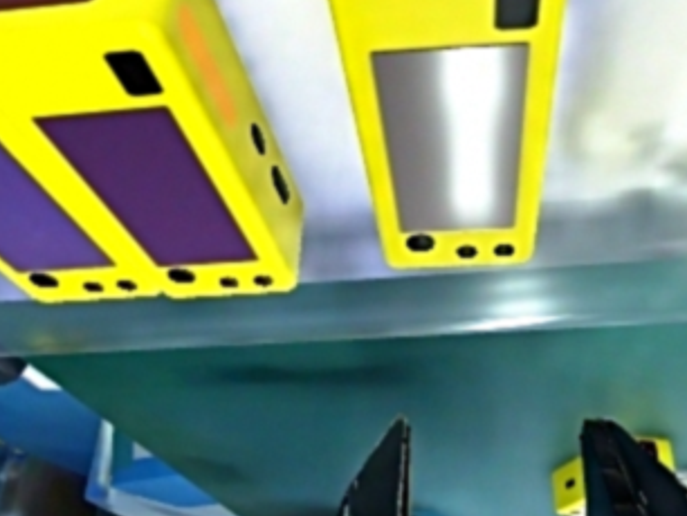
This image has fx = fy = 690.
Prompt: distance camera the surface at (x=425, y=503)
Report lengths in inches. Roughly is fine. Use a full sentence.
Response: The distance from the camera to the surface at (x=425, y=503) is 15 in.

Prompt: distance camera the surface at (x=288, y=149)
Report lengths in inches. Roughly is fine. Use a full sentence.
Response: The distance from the camera to the surface at (x=288, y=149) is 5 in.

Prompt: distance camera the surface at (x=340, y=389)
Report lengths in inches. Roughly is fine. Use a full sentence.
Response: The distance from the camera to the surface at (x=340, y=389) is 9 in.

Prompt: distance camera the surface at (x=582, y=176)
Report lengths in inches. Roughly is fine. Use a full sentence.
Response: The distance from the camera to the surface at (x=582, y=176) is 5 in.

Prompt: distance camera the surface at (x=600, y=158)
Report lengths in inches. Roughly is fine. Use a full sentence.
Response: The distance from the camera to the surface at (x=600, y=158) is 5 in.

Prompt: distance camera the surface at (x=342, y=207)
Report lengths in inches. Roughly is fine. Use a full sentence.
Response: The distance from the camera to the surface at (x=342, y=207) is 5 in.

